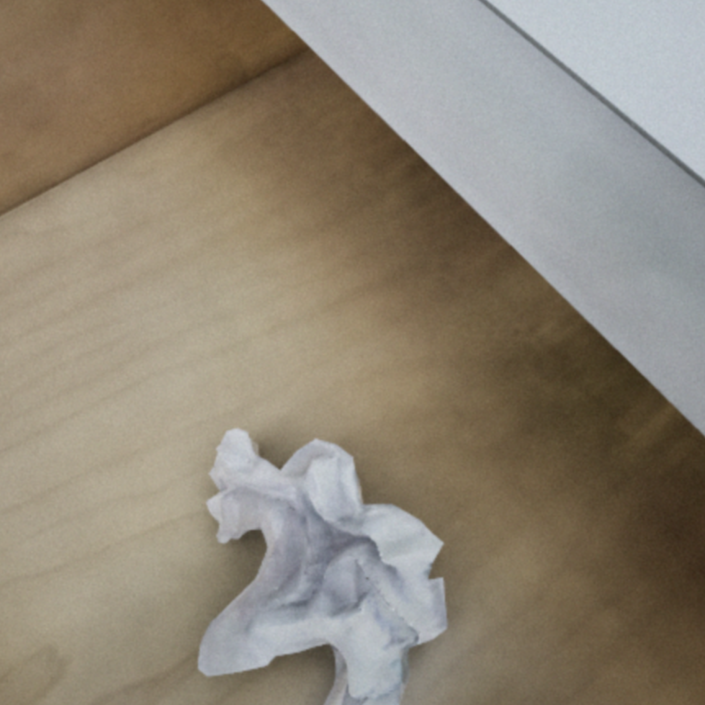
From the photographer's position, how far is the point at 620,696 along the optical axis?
182 mm

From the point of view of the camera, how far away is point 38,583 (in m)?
0.201

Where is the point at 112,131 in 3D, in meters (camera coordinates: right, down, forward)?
(-0.108, -0.098, 0.275)

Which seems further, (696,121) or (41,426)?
(41,426)

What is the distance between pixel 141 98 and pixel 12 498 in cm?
17.9

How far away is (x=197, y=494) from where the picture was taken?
0.702 feet

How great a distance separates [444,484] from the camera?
0.702 feet

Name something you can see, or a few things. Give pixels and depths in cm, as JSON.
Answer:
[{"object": "white paper", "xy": [359, 568], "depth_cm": 16.4}]

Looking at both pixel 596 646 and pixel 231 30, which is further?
pixel 231 30

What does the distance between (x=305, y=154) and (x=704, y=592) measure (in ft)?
0.803

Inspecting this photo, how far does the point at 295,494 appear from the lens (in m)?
0.177

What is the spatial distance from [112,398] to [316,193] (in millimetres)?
126

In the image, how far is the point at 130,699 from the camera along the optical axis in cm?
18.5

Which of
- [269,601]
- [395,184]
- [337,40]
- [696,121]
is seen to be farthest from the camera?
[395,184]

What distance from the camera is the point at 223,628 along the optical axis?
0.555 feet

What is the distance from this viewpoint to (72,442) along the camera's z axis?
224 mm

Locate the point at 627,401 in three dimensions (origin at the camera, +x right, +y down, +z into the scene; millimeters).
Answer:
(109, 20, 227)

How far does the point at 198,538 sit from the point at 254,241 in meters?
0.129
